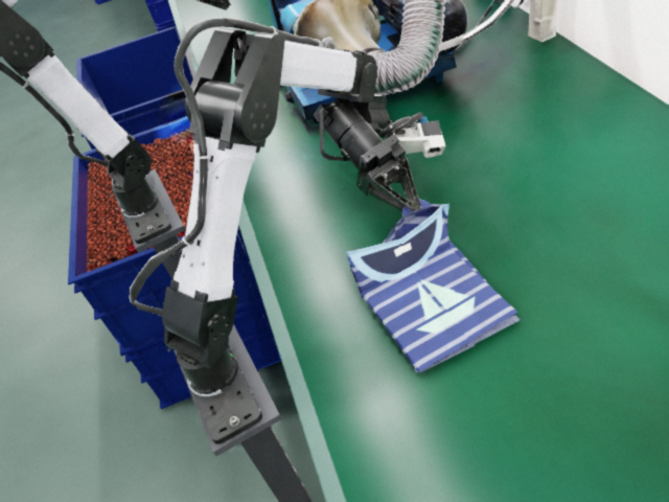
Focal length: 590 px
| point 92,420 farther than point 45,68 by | 866 mm |
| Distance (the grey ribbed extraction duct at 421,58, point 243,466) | 1127 mm |
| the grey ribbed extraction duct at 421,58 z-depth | 995 mm |
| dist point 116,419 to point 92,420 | 79 mm |
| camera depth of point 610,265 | 830 mm |
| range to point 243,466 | 1554 mm |
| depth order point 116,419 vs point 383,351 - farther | point 116,419 |
